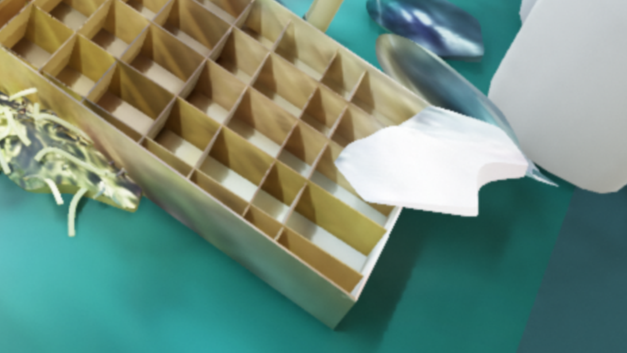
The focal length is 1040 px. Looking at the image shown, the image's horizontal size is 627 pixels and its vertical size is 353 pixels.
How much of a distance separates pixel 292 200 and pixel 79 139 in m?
0.264

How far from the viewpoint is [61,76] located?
123.1 cm

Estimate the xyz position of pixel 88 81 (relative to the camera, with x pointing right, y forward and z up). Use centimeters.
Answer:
(-27.4, 124.3, 11.5)

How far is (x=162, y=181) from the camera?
1147mm

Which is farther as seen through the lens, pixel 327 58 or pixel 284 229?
pixel 327 58

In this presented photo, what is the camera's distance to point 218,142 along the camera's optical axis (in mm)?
1227

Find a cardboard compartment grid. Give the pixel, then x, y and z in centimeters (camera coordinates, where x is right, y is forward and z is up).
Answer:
(354, 236), at (4.7, 123.5, -6.9)

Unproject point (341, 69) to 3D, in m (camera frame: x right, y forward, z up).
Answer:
(0.037, 1.394, 0.143)

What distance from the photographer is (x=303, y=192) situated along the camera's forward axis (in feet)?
4.015

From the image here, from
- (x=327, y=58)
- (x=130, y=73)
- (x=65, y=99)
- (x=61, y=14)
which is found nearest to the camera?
(x=65, y=99)

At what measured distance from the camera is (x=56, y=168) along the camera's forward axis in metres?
1.128

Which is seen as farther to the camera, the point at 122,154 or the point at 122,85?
the point at 122,85

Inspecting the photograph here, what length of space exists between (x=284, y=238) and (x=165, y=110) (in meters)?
0.201

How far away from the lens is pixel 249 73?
4.443ft

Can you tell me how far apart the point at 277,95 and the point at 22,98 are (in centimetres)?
34.5

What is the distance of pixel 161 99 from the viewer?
1.219 m

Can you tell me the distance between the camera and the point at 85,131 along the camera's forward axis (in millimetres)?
1154

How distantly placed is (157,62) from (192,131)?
12.7 cm
